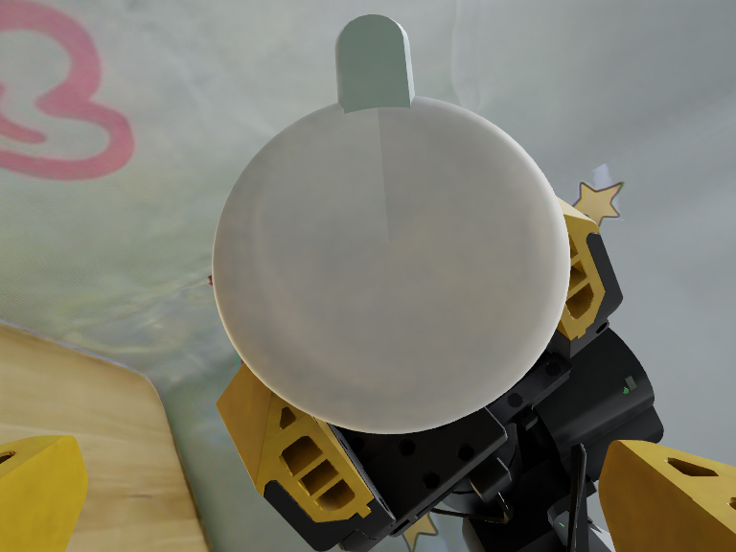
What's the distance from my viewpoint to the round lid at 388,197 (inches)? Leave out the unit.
5.1

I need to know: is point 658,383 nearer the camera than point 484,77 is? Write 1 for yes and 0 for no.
0

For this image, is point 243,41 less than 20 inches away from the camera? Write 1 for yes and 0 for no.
1

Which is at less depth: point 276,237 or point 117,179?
point 276,237

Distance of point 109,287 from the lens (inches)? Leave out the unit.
18.8

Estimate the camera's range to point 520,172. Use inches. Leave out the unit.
5.0

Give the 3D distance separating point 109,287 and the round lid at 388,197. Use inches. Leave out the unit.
16.7

